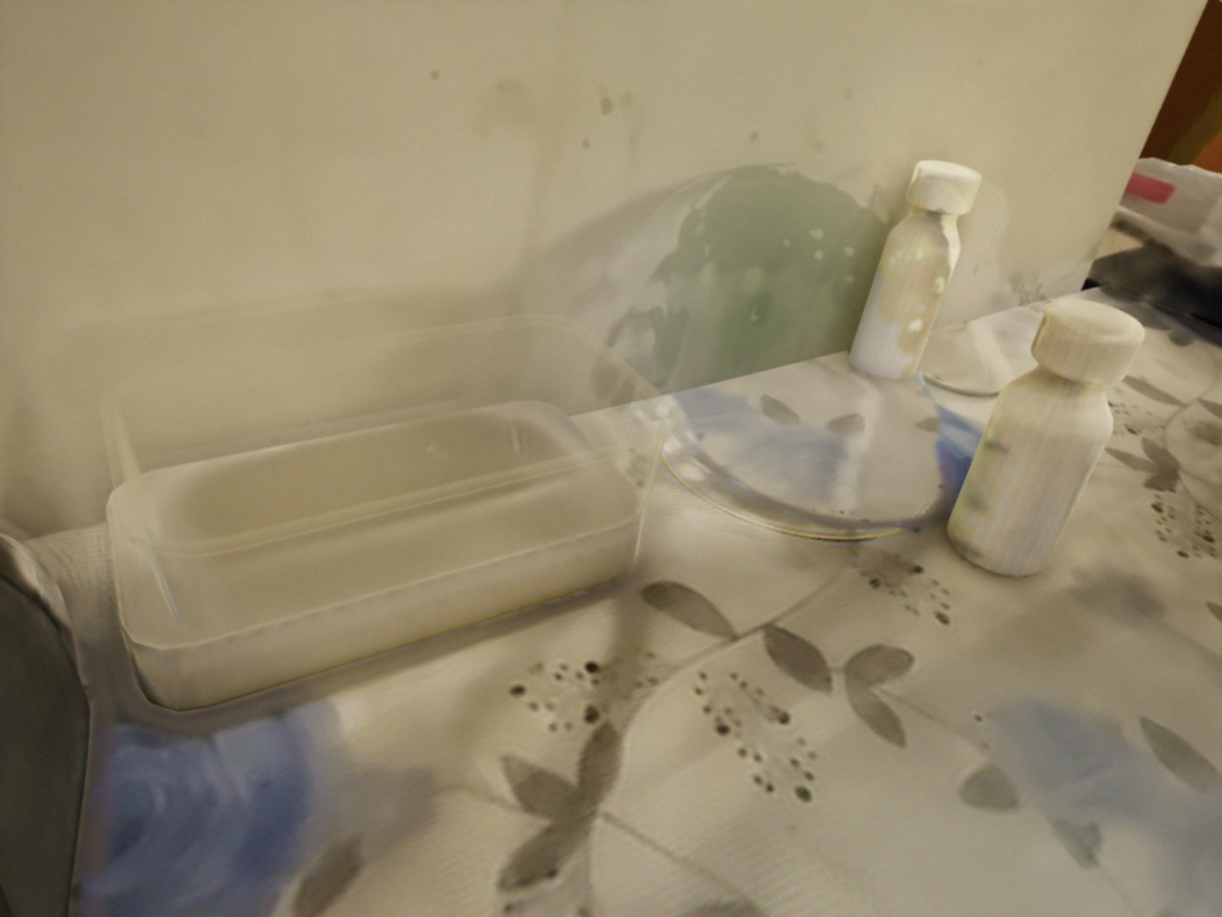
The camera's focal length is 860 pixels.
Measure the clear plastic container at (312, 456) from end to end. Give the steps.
Actual size: about 16.9 cm
Opposite edges: (110, 548), (657, 468)
Size in pixels = sqrt((657 - 110)^2 + (548 - 468)^2) = 553 px
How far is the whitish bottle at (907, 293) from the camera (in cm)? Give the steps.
Actual size: about 8.7 cm
Opposite edges: (879, 378), (934, 212)
Size in pixels = sqrt((934 - 879)^2 + (378 - 212)^2) = 175 px
Distance from the camera = focal length * actual size / size in pixels = 860 * 8.7 / 175 = 42.8 cm
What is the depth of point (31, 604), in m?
0.22
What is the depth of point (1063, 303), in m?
0.29
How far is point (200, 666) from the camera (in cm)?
23.3
